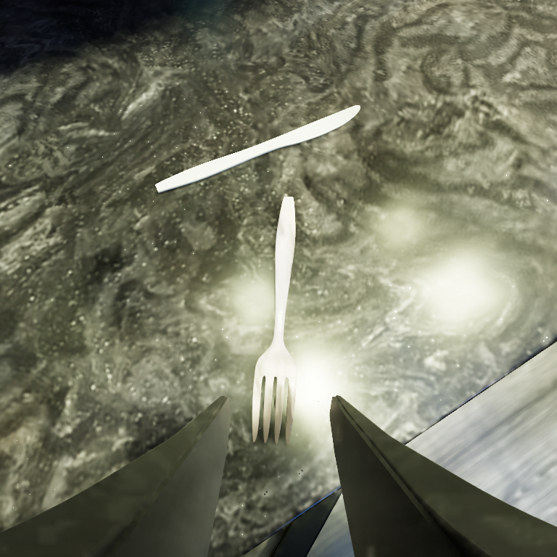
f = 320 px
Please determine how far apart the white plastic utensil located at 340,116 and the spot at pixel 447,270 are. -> 16 centimetres
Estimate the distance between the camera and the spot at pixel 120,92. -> 29 centimetres
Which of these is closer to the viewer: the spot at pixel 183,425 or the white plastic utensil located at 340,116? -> the spot at pixel 183,425
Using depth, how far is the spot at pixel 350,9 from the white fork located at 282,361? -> 36 centimetres
